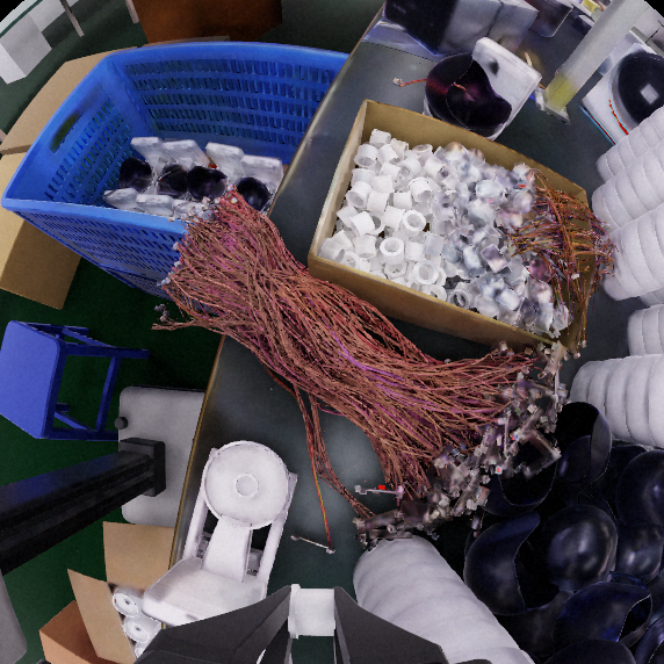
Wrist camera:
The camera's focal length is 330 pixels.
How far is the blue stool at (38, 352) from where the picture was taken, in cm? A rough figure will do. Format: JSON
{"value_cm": 65}

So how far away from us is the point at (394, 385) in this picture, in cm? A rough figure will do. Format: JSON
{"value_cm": 31}

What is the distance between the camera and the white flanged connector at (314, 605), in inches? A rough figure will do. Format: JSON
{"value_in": 4}

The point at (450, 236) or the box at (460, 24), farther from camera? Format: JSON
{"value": "box at (460, 24)"}

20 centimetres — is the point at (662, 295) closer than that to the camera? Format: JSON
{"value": false}

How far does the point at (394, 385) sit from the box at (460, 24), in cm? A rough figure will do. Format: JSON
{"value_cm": 65}

